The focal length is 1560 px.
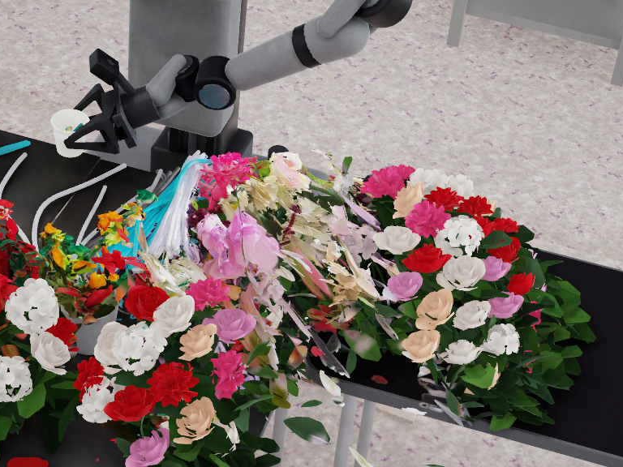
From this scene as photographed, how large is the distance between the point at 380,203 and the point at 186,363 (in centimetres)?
47.5

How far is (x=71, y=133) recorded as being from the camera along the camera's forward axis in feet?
7.641

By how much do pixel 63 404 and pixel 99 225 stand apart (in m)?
0.229

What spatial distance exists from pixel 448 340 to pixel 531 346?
123 millimetres

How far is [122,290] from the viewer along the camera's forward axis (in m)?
1.985

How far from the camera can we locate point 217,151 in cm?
279.7

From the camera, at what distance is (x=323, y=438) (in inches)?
78.94

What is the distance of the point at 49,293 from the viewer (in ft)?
6.187

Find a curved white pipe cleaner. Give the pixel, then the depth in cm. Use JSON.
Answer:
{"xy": [111, 171], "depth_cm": 239.5}

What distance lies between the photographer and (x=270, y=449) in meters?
1.951

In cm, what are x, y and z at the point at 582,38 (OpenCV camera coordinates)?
(63.2, -45.6, 363.8)

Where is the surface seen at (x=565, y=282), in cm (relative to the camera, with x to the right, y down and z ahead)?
(36.7, 7.1, 224.3)

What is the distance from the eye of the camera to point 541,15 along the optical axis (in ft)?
12.038

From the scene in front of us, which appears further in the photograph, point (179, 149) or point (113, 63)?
point (179, 149)

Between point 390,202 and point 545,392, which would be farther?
point 390,202

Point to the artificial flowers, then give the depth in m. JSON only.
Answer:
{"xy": [0, 396], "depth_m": 1.869}

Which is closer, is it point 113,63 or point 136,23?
point 113,63

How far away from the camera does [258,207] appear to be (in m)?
2.160

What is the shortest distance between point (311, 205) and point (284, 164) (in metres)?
0.074
